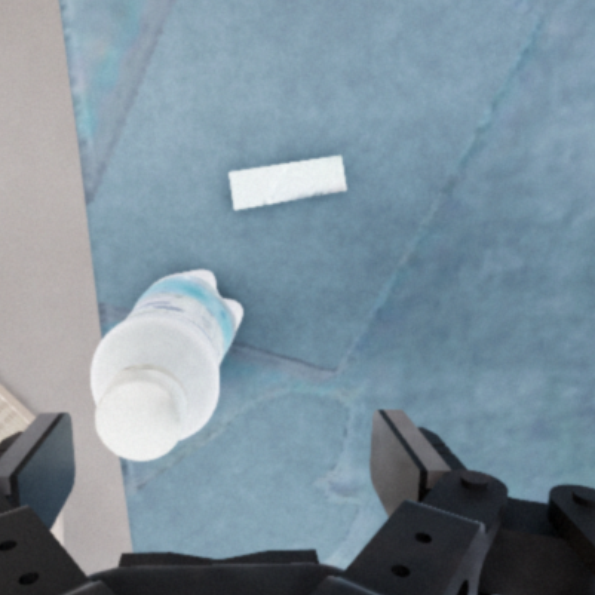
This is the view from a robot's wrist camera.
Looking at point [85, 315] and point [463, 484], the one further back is point [85, 315].
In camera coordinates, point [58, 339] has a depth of 1.064m.
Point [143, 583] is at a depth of 0.075m.
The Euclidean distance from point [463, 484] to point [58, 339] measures 1.089m.
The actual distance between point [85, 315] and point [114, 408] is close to 0.952m.
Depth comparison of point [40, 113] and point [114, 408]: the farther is point [40, 113].
